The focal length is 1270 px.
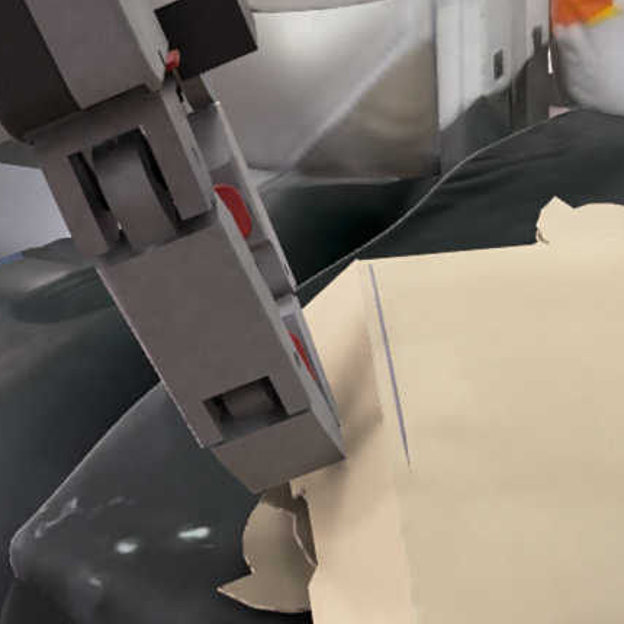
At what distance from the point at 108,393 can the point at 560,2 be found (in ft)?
1.445

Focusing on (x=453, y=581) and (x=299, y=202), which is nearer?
(x=453, y=581)

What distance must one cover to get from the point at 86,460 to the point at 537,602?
0.279 metres

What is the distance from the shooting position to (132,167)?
0.334 metres

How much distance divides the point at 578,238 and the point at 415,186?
0.644 ft

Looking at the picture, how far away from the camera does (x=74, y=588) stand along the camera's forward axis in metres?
0.494

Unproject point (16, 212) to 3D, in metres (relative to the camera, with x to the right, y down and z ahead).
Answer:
(-0.242, -0.081, 1.037)

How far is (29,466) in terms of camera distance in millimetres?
697

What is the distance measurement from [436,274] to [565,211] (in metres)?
0.203

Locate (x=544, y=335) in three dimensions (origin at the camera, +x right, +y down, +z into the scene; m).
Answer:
(0.082, 0.008, 0.452)

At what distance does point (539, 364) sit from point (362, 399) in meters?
0.061

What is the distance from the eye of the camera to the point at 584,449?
38.7 cm

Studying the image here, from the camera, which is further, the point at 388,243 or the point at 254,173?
the point at 254,173

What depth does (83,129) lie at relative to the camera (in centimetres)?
33.0

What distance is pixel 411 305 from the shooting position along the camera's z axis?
0.482 metres

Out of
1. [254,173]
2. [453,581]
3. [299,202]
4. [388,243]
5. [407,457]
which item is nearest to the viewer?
[453,581]

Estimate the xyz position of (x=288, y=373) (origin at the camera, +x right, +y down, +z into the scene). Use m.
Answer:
(-0.007, 0.018, 0.376)

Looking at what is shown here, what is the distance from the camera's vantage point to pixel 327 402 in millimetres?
440

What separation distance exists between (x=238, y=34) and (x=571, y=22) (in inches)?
23.06

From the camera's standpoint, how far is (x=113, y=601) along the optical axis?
1.586 feet

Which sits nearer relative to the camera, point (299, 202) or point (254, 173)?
point (299, 202)

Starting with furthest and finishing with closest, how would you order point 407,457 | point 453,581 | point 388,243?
1. point 388,243
2. point 407,457
3. point 453,581

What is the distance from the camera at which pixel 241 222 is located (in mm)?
434
